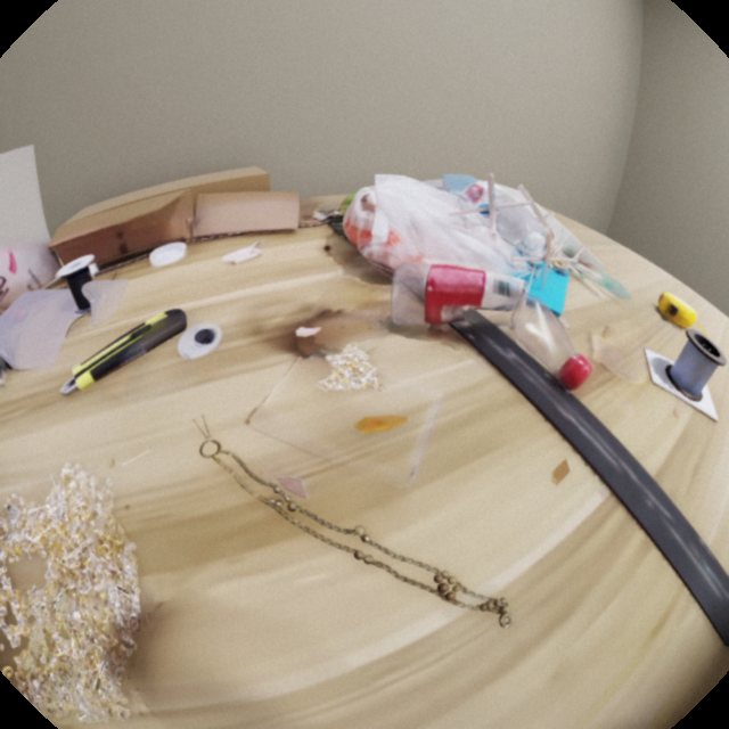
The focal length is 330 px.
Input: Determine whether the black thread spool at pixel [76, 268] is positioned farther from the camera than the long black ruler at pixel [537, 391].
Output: Yes.
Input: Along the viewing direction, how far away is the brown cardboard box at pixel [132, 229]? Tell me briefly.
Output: 0.433 meters.
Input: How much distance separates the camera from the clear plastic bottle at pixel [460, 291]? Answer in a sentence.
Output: The clear plastic bottle at pixel [460, 291] sits about 0.261 meters away.
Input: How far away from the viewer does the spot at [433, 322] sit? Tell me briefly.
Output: 0.289 meters or so.
